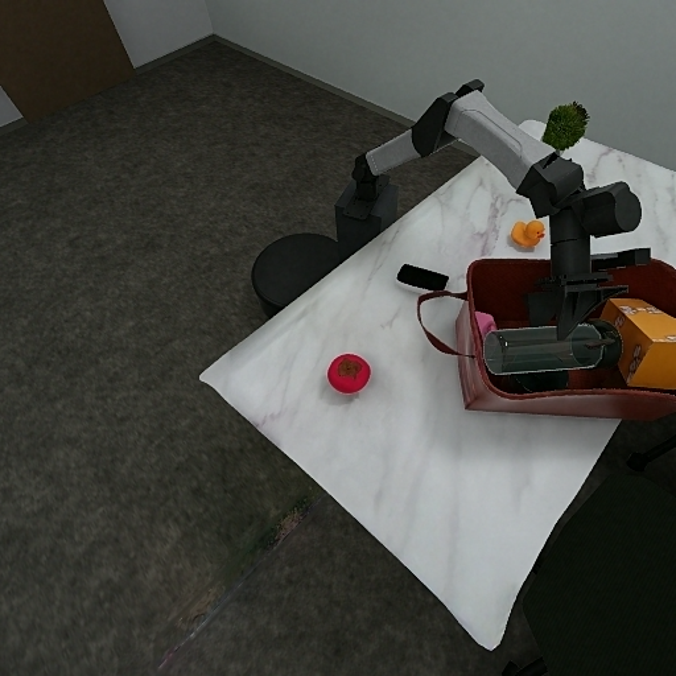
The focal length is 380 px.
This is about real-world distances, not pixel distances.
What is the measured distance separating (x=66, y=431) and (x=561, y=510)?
1.73 meters

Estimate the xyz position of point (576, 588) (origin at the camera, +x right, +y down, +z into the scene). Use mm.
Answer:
(510, 536, 817)

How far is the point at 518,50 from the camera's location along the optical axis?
5.995 feet

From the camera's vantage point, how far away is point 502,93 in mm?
2000

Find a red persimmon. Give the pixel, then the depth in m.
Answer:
(346, 370), 0.719 m

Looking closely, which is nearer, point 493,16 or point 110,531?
point 110,531

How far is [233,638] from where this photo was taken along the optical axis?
1.16 metres

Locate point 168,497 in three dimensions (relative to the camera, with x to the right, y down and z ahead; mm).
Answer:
(-617, 579, 1388)

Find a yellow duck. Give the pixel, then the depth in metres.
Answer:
[535, 231], 0.888 metres

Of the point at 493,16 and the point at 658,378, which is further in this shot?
the point at 493,16

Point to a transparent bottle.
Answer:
(519, 346)

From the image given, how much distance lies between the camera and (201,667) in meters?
1.13

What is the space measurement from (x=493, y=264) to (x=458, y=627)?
43.09 inches

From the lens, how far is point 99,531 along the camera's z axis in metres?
1.34

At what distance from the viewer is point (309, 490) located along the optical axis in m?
1.37

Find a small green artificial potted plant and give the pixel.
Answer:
(560,135)

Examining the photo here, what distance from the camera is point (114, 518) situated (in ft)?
4.46

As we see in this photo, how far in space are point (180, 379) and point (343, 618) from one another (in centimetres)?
108.2

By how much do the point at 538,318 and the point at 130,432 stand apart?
1.52 metres

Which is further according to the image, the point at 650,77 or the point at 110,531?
the point at 650,77

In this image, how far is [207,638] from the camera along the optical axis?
3.815ft
